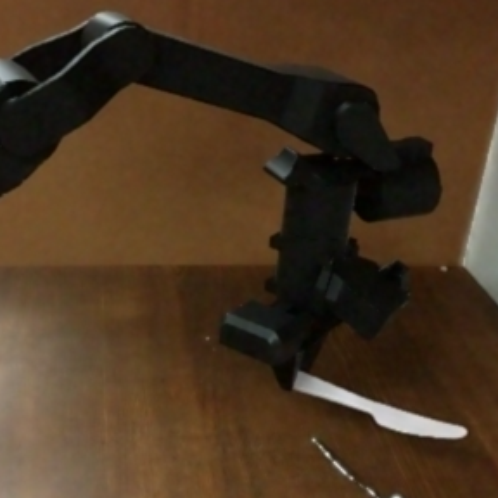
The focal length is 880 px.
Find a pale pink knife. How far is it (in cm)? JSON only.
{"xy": [325, 388], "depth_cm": 78.7}
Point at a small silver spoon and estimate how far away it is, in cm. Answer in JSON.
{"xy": [320, 443], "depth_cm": 85.1}
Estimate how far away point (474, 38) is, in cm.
108.1
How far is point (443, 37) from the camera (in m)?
1.077
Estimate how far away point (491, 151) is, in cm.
115.9
